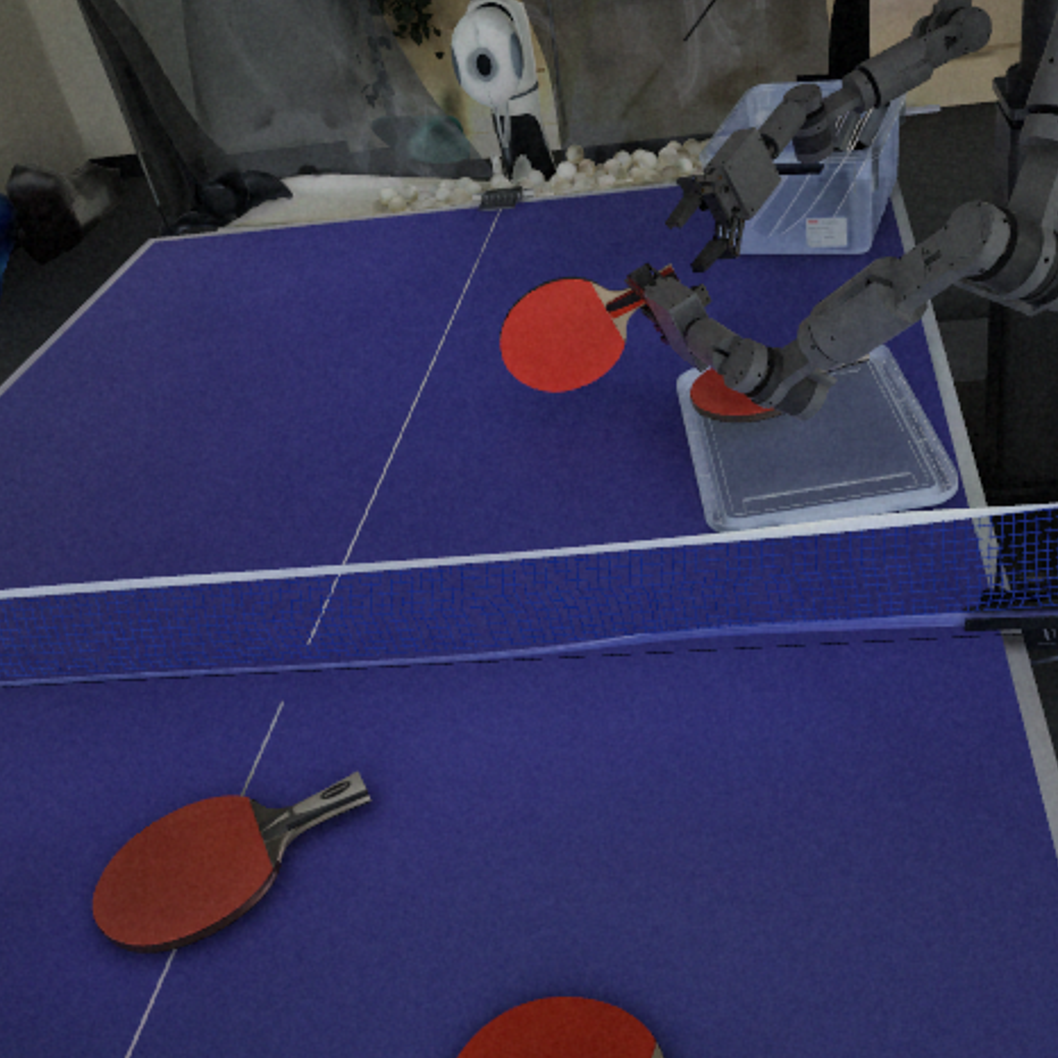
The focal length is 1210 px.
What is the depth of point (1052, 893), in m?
0.96
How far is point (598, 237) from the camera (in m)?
2.19
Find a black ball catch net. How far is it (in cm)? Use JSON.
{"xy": [248, 14], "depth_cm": 250.6}
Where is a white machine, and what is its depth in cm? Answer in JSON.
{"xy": [491, 66], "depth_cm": 233.4}
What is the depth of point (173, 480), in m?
1.69
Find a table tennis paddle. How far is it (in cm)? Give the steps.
Position in the image: (546, 323)
Endpoints: (538, 390), (588, 279)
Size in the image = √((588 - 538)² + (390 - 279)²) = 122 px
Real size ≈ 16.9 cm
Depth = focal length × real size / size in the image = 1210 × 16.9 / 122 = 167.6 cm
